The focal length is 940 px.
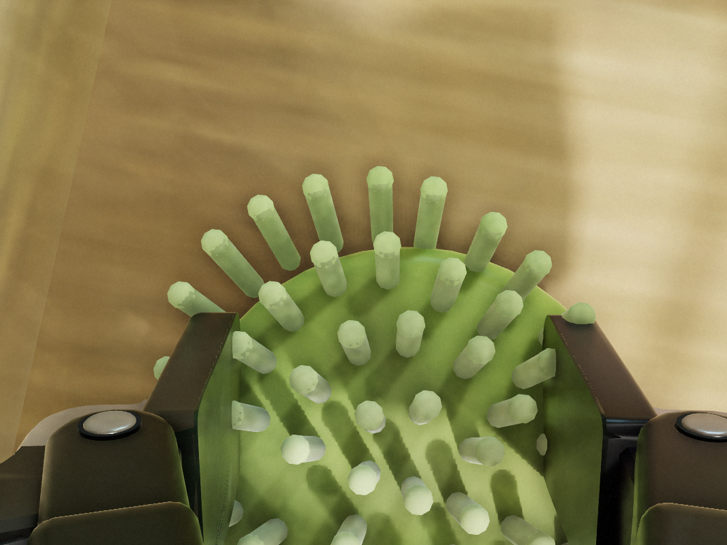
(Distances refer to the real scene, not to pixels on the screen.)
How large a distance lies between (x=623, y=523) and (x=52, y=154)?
0.114m

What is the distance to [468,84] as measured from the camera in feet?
0.536

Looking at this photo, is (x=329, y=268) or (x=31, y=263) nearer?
(x=329, y=268)

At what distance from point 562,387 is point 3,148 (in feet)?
0.341

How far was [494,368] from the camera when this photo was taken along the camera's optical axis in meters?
0.133

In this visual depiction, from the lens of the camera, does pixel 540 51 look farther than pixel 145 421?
Yes

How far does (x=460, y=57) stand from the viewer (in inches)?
6.43

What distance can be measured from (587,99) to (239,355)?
0.259 ft

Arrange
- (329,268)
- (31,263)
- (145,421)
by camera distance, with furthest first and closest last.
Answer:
(31,263) → (329,268) → (145,421)

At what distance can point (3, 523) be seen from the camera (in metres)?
0.082

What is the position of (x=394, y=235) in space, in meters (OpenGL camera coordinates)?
(0.004, 0.005, -0.127)

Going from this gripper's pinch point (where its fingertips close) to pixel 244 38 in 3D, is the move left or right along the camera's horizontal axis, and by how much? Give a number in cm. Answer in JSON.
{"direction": "left", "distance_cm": 2.5}

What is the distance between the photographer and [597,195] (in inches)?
6.41

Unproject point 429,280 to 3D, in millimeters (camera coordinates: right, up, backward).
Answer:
(10, -1, -136)

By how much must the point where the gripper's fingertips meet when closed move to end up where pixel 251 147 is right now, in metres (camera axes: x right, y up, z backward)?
(-0.023, 0.037, -0.026)

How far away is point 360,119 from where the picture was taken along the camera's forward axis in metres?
0.163

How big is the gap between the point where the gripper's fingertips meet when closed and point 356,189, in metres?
0.039

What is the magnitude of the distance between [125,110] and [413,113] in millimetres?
50

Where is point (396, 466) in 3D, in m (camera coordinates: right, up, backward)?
(0.005, -0.027, -0.130)

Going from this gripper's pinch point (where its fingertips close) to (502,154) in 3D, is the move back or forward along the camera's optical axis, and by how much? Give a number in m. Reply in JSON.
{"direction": "forward", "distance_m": 0.026}

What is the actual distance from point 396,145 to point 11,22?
0.070 m

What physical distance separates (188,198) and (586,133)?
0.070 m

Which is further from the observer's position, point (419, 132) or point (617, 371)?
point (419, 132)

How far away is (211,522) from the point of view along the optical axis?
0.106m

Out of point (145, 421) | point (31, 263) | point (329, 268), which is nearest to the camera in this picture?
point (145, 421)

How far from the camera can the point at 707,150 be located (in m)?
0.163

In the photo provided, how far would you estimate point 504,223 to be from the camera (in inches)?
5.07
